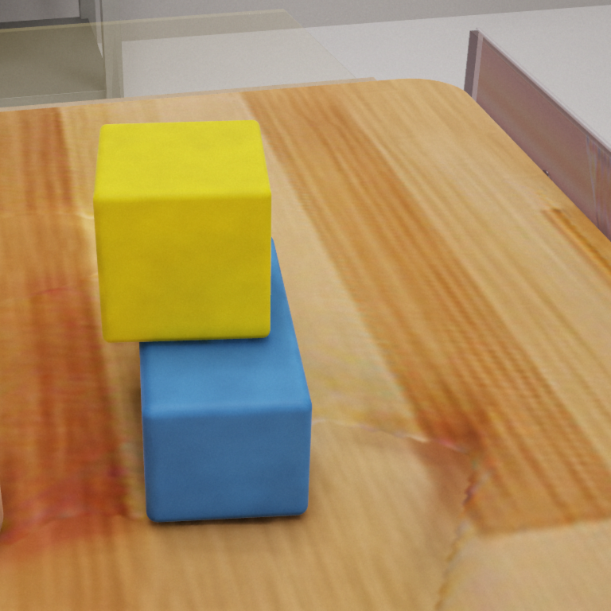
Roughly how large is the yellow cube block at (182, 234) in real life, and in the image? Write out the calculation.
True size ≈ 4.3 cm
Edge pixels: (179, 121), (186, 340)
Size in pixels = sqrt((186 - 179)^2 + (340 - 121)^2) = 219 px
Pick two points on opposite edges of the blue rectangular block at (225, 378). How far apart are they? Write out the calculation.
True size ≈ 2.9 cm
Edge pixels: (140, 383), (305, 375)
Size in pixels = sqrt((305 - 140)^2 + (383 - 375)^2) = 165 px
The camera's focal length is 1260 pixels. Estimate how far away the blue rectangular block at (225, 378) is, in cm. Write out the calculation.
Depth = focal length * true size / size in pixels = 1260 * 2.9 / 165 = 22.1 cm
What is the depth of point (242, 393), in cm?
22.0
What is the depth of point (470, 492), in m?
0.24
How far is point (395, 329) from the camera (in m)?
0.29
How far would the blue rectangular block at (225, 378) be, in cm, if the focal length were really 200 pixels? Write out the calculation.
Depth = focal length * true size / size in pixels = 200 * 2.9 / 165 = 3.5 cm
